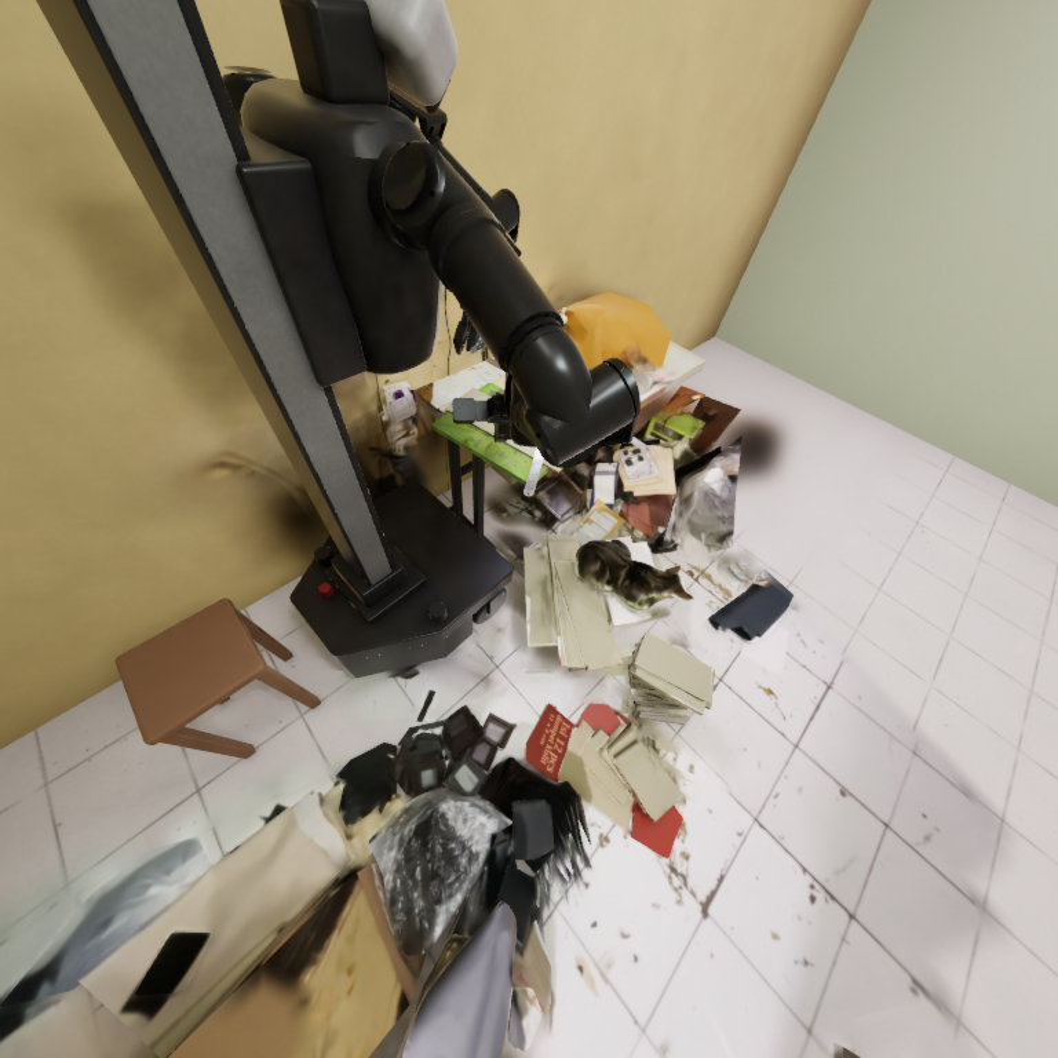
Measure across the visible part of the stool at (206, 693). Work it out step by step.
Actual size: about 46.2 cm
Edges: (140, 730), (287, 649)
Apparent size = sqrt((287 - 140)^2 + (730 - 649)^2) = 168 px
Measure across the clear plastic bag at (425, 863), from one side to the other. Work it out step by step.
Actual size: about 29.0 cm
Edges: (376, 832), (469, 891)
Apparent size = sqrt((469 - 376)^2 + (891 - 832)^2) = 110 px
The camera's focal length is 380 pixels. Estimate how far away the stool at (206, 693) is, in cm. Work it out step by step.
Distance from the camera = focal length * actual size / apparent size = 380 * 46.2 / 168 = 104.5 cm
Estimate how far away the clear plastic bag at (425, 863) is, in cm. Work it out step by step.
Distance from the camera = focal length * actual size / apparent size = 380 * 29.0 / 110 = 100.2 cm
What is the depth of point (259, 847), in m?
1.05
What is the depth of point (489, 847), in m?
0.99
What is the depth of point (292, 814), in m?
1.10
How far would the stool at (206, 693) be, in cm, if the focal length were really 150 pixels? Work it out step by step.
Distance from the camera = focal length * actual size / apparent size = 150 * 46.2 / 168 = 41.2 cm
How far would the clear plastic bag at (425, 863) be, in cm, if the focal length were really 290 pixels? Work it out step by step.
Distance from the camera = focal length * actual size / apparent size = 290 * 29.0 / 110 = 76.5 cm
